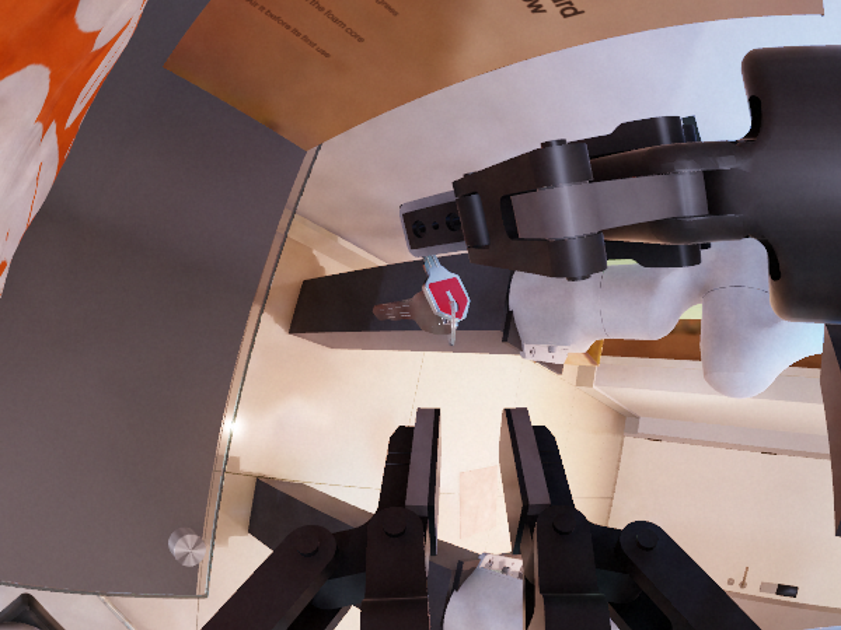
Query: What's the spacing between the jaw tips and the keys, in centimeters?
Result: 6.3
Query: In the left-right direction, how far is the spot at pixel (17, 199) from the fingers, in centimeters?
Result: left by 22.5
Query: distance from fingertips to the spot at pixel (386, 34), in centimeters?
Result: 26.5
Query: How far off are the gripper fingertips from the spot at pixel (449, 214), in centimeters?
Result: 7.7
